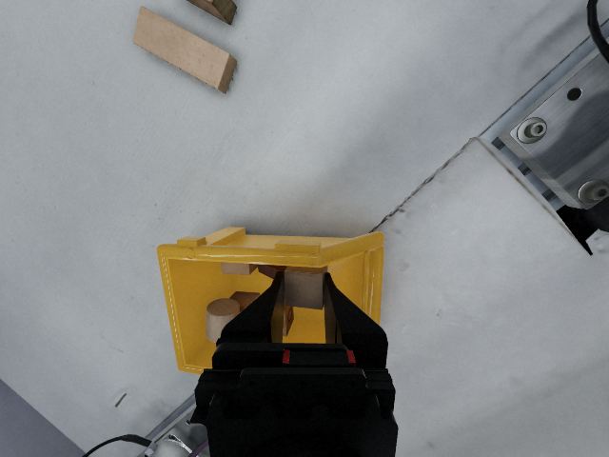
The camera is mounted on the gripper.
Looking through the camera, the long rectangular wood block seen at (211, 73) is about 8 inches away.
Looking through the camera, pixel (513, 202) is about 8 inches away.
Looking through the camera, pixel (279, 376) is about 4 inches away.
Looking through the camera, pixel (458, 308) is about 9 inches away.
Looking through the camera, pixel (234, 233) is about 9 inches away.
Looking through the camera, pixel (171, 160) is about 10 inches away.
